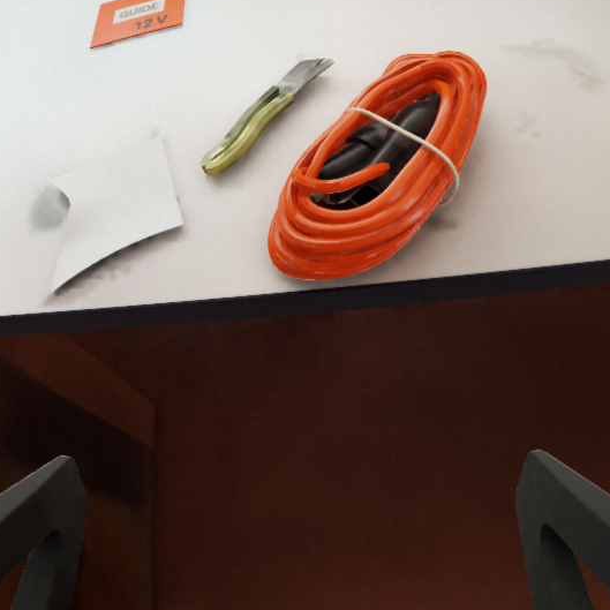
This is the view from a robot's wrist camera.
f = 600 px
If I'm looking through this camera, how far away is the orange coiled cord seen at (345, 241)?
approximately 0.259 m
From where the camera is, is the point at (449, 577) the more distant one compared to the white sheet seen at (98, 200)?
yes
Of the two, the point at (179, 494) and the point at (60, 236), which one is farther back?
the point at (179, 494)
